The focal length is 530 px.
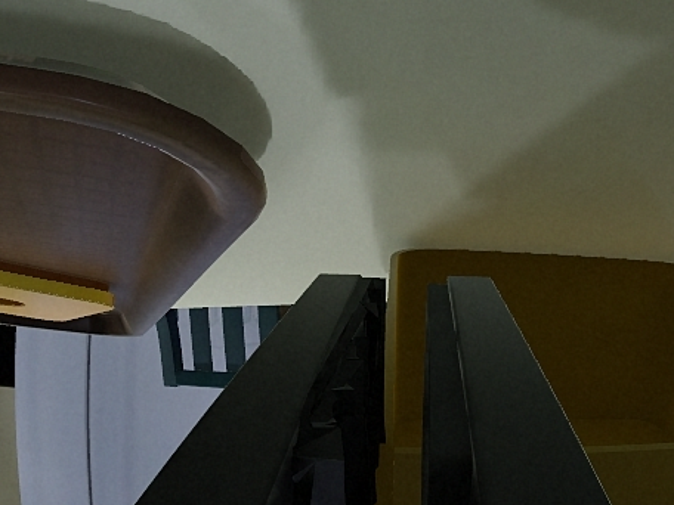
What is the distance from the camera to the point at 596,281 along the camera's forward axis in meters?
0.208

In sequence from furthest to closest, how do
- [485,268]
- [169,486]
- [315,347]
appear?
[485,268] > [315,347] > [169,486]

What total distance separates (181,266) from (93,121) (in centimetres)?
10.6

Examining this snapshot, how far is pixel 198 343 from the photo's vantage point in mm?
764

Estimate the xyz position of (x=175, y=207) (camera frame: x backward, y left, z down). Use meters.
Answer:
(-0.156, 0.049, -0.014)

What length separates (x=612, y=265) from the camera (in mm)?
205

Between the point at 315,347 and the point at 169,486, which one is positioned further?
the point at 315,347

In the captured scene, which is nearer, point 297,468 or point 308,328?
point 297,468

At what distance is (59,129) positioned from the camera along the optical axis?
120 mm

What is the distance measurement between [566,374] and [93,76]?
0.215 meters

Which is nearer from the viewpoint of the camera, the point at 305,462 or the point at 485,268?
the point at 305,462

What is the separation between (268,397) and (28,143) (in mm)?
123

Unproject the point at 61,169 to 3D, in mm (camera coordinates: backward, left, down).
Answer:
(-144, 82, -26)

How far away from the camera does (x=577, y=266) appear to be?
0.207 metres

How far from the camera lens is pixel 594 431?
21.2 cm

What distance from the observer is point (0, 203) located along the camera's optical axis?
6.69 inches

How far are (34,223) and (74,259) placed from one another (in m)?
0.058

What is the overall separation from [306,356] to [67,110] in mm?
60

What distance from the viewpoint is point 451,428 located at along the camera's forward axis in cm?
3.7

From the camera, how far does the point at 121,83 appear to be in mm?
98

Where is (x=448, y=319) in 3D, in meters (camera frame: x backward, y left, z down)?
(-0.061, -0.013, 0.008)

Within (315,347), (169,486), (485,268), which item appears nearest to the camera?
(169,486)
